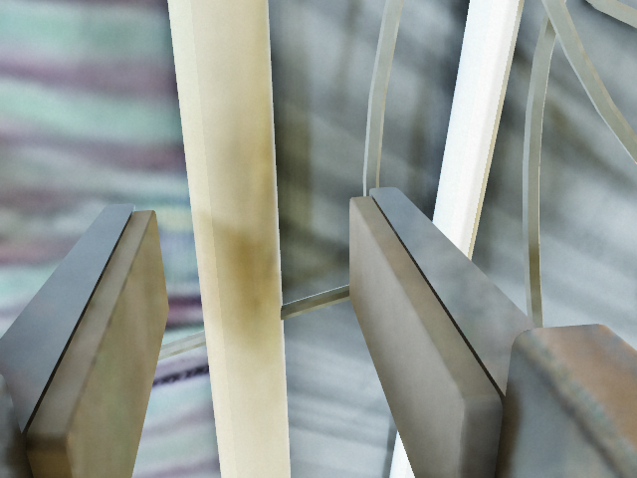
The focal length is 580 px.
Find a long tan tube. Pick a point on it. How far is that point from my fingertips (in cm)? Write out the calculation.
Where the fingertips would meet: at (256, 254), depth ≈ 9.0 cm
Long tan tube: at (217, 147), depth ≈ 8.8 cm
Forward = object depth - fingertip depth = 8.8 - 9.0 = -0.2 cm
Right of the fingertips ≈ -0.6 cm
Down from the fingertips ≈ -1.6 cm
Straight-line distance = √(forward² + right² + down²) = √((-0.2)² + (-0.6)² + (-1.6)²) = 1.7 cm
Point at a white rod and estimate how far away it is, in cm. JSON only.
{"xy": [478, 114], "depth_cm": 9.3}
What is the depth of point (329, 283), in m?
0.115
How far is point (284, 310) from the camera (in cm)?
10.6
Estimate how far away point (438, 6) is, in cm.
9.5
